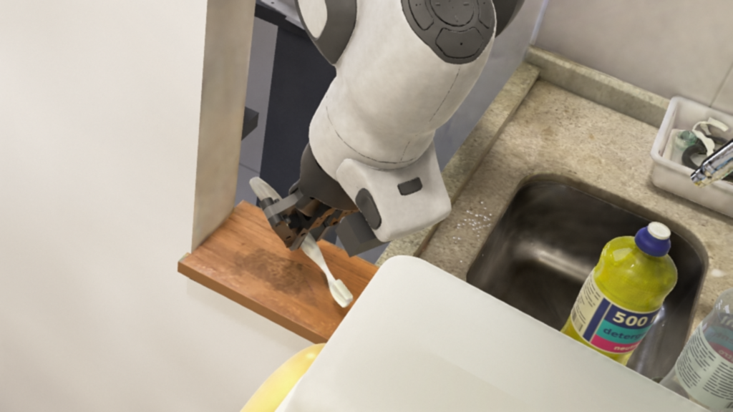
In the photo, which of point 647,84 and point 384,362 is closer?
point 384,362

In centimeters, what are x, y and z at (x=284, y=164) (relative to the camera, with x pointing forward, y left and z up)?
(177.4, 16.2, 8.3)

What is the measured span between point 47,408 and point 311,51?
75.3 centimetres

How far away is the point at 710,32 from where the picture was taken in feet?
4.948

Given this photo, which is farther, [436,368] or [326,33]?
[326,33]

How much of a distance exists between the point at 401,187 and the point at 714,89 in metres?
1.070

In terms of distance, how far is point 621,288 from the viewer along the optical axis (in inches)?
27.23

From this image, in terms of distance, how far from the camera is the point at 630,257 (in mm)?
693

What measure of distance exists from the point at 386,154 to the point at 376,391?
26.6 centimetres

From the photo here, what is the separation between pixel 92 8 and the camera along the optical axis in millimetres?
744

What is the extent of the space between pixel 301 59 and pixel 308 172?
91.5 cm

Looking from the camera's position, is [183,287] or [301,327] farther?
[183,287]

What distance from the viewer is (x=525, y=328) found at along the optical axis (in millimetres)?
474

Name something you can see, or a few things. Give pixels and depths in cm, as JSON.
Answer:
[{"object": "chrome faucet", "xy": [702, 179], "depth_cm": 116.6}, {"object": "white toothbrush", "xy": [335, 290], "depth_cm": 82.4}]

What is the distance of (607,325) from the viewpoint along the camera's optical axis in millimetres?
714

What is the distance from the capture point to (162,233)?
866 millimetres

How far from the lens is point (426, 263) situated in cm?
49.3

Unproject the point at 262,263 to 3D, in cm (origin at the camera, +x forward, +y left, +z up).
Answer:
(87.5, 10.1, -5.6)
